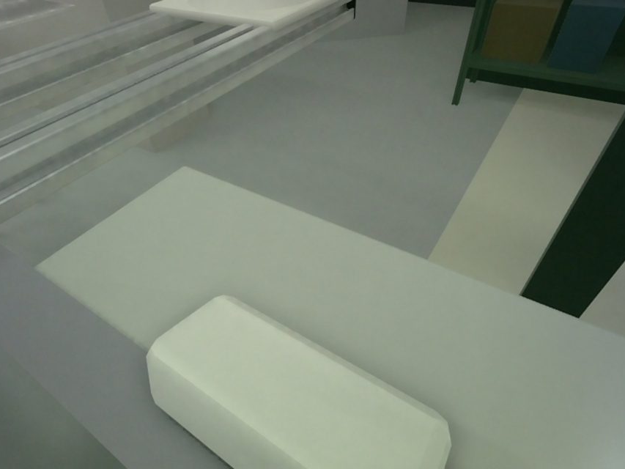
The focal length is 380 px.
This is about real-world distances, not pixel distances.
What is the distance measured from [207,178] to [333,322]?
4.64 inches

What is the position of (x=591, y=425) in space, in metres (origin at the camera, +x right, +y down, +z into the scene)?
(0.083, 0.057, 0.120)

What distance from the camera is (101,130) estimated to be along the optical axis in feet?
0.70

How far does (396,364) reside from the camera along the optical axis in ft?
0.44

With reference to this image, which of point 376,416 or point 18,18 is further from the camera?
point 18,18

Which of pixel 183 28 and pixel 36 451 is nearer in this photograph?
pixel 36 451

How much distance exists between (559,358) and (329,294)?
0.08 m

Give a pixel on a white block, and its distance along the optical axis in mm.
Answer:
(300, 392), 97 mm

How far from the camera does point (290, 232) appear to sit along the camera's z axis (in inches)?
7.20

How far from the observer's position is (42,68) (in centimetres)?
27.8

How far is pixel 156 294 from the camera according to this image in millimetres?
156

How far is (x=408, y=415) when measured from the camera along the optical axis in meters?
0.10

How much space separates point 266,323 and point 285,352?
1.2cm

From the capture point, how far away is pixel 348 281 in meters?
0.16

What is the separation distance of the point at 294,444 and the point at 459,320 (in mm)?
86

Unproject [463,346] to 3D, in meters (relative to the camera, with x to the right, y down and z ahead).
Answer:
(0.053, 0.040, 0.139)

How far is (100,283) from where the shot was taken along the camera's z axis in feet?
0.53

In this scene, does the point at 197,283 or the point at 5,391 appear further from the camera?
the point at 197,283
